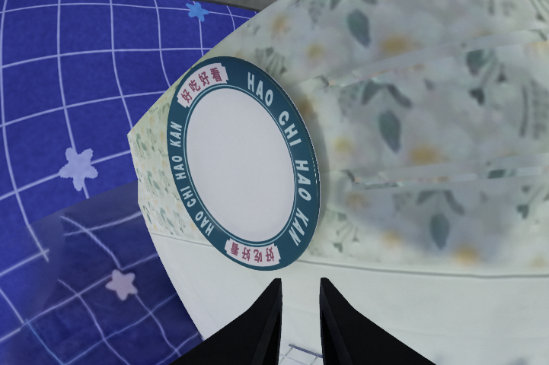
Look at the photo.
[request] With 50 mm more along my pointing direction, would I still be short of the green rimmed white plate at [272, 209]?
[reply] Yes.
[request] Looking at the wrist camera feed, what's the up/down separation between pixel [185, 93] and the gripper's pointing line?
[reply] 89 mm up.
[request] Follow the gripper's pointing line: does it get within 40 mm of the green rimmed white plate at [272, 209]?
[reply] Yes.
